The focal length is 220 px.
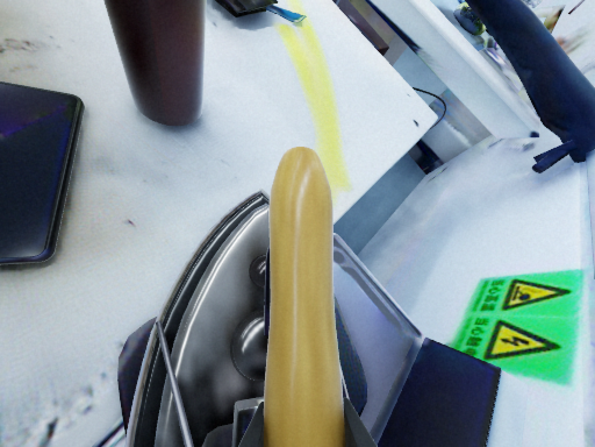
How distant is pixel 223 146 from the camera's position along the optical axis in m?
0.264

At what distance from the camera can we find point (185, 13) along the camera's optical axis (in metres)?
0.160

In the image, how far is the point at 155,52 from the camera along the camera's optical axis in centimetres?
17.5

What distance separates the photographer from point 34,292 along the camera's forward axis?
0.158 meters

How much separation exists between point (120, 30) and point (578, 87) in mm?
848

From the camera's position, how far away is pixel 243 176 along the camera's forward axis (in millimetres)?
260

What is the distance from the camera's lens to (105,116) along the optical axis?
0.729 feet

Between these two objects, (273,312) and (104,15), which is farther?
(104,15)

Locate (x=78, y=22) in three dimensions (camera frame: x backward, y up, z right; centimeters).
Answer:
(-24.8, 22.5, -24.6)

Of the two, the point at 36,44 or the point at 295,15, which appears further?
the point at 295,15

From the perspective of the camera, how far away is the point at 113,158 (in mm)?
211

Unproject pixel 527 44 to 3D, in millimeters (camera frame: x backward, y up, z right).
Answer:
(-520, 420, 540)

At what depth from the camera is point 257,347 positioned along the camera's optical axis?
0.137 m

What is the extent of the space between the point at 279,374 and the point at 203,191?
0.200 meters

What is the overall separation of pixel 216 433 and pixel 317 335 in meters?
0.096

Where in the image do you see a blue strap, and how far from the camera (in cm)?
(298, 16), 42.4 cm

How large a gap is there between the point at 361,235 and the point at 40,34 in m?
1.284

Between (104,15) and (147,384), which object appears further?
(104,15)
